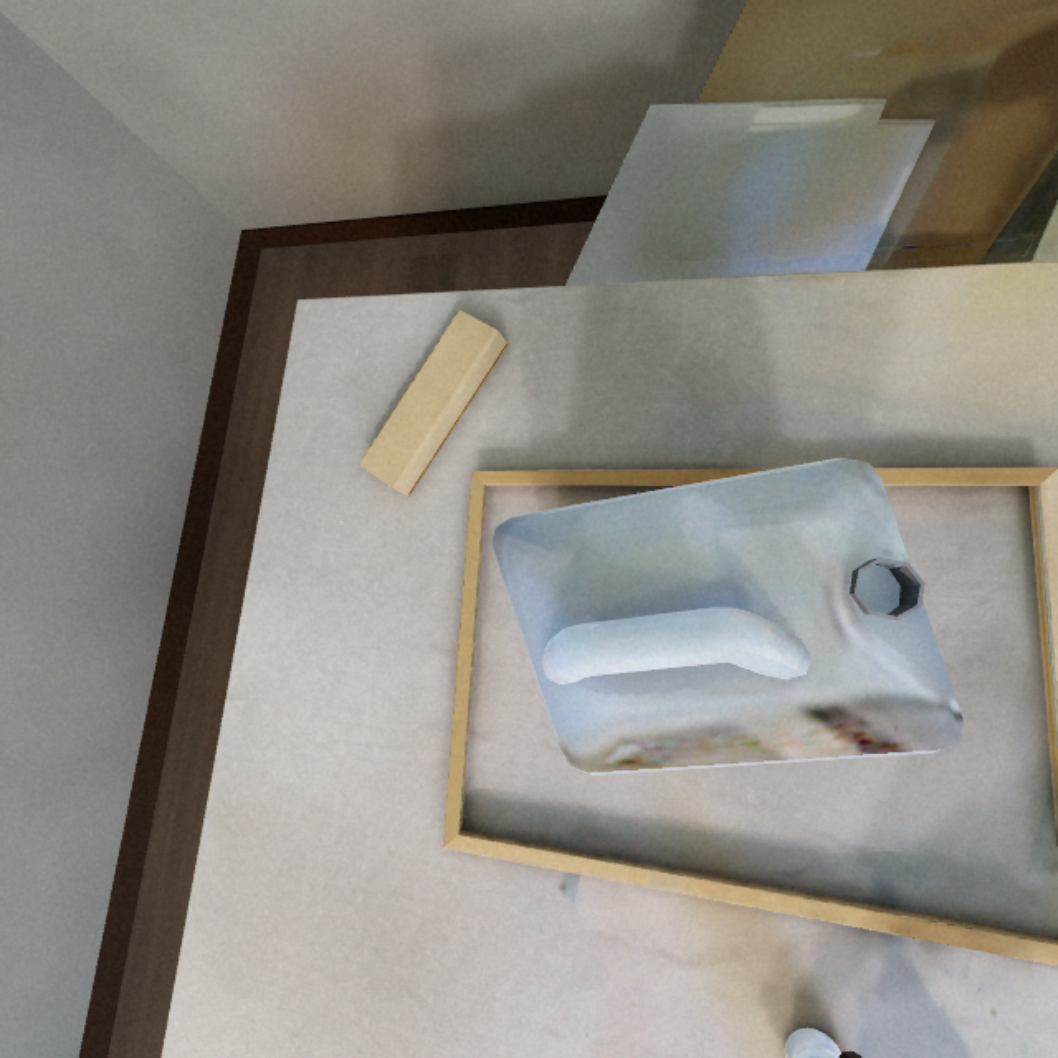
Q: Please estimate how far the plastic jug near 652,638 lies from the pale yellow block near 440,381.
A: 14.2 inches
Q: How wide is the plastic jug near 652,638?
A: 6.3 inches
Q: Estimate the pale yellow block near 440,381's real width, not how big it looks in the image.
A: 2.2 inches
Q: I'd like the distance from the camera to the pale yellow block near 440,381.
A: 19.0 inches
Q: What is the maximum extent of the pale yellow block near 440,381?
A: 6.8 inches
